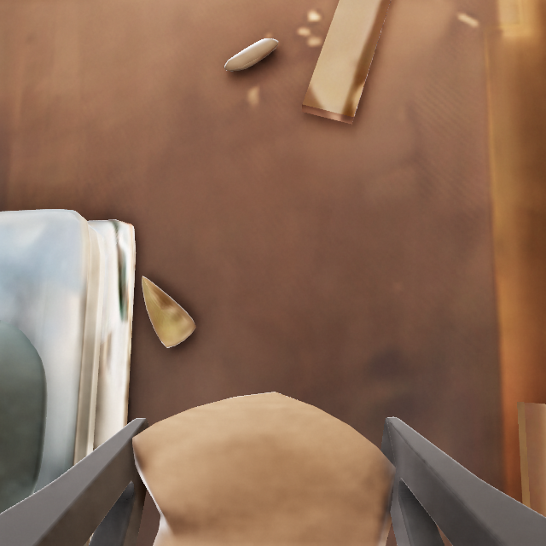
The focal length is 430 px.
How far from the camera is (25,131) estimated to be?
9.27 inches

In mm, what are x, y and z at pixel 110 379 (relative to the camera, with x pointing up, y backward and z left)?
(-48, -194, 73)

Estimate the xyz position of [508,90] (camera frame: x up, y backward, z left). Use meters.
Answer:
(0.096, -0.226, -0.123)

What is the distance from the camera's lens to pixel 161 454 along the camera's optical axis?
0.306ft

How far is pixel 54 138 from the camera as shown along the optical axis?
233 mm

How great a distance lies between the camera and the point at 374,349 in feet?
0.65

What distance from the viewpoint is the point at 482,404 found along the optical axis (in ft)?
0.62

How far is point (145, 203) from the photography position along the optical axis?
0.726 ft

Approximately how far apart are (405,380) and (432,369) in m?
0.01

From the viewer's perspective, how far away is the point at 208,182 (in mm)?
222

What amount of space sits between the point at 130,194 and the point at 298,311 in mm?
105

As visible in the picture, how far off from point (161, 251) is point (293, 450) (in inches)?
5.71

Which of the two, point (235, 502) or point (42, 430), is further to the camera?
point (42, 430)

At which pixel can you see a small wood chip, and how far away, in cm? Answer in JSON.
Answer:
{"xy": [269, 45], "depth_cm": 23.2}

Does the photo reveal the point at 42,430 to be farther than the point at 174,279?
No

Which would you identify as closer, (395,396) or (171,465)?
(171,465)

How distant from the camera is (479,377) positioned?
192mm

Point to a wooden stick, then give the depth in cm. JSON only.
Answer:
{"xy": [361, 25], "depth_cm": 23.7}
